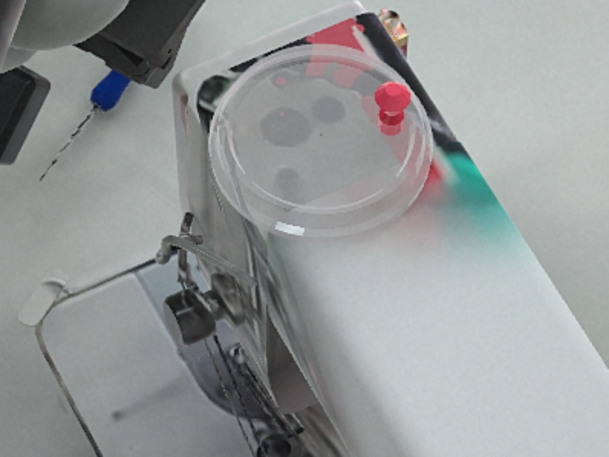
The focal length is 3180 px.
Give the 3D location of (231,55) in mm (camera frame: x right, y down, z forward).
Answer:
(-29, -68, 1246)

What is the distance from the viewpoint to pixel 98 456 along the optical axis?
1393 millimetres

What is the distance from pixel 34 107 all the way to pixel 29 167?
0.124 meters

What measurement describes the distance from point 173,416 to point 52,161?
0.144 meters

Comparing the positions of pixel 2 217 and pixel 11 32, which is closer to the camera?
pixel 11 32

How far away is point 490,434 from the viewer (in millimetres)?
1145

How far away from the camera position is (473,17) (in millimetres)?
1521

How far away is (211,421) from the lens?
4.602 feet

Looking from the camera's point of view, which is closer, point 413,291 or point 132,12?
point 413,291

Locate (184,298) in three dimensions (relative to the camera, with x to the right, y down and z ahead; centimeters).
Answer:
(-4.9, 2.8, 128.4)

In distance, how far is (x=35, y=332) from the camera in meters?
1.426

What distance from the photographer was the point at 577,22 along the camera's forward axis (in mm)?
1521

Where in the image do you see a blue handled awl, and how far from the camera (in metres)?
(100, 97), 1.478 metres

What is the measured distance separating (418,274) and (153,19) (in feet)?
0.794

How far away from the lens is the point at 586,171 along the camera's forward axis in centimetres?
147.6

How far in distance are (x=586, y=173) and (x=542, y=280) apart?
0.988 ft

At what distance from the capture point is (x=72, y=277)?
4.729 ft

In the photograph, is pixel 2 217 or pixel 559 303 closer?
pixel 559 303
